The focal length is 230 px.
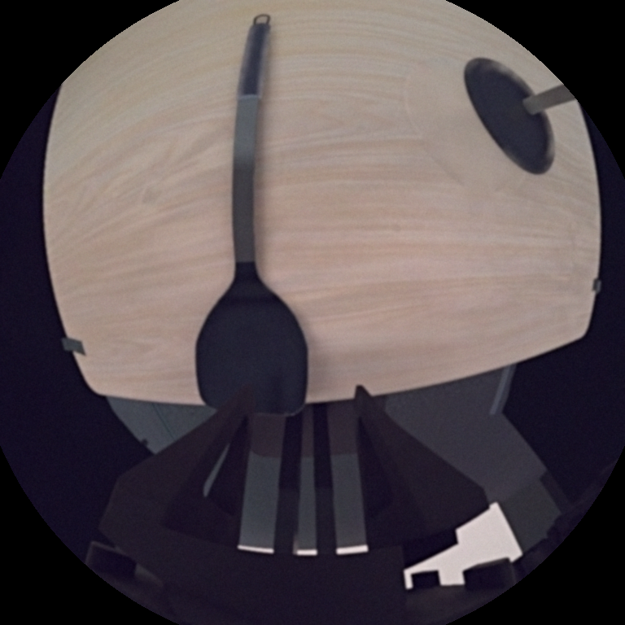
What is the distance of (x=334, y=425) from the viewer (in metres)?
0.853

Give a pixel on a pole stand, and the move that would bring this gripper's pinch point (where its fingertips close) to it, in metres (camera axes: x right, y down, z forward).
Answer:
[531, 163], offset (0.225, -0.190, 0.016)

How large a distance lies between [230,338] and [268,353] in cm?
3.3

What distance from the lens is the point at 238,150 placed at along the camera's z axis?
0.130m

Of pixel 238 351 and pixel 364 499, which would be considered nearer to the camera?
pixel 364 499

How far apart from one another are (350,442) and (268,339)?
914mm

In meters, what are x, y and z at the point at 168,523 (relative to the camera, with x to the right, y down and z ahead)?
(-0.033, 0.048, 0.030)

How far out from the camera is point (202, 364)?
171 mm

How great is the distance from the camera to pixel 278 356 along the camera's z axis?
17.7 centimetres

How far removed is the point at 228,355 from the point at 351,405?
2.449 ft

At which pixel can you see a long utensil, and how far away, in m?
(268,358), 0.177 m

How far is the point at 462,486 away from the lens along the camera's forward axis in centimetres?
3.8

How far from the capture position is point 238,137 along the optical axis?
0.126 meters

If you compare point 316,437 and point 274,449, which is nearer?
point 316,437

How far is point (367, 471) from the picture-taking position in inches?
3.20

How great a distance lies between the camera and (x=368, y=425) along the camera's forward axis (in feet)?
0.261

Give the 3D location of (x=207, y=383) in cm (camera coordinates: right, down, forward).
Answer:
(-8.5, 5.7, 17.0)

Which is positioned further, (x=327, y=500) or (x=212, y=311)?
(x=327, y=500)

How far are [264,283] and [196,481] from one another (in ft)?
0.458
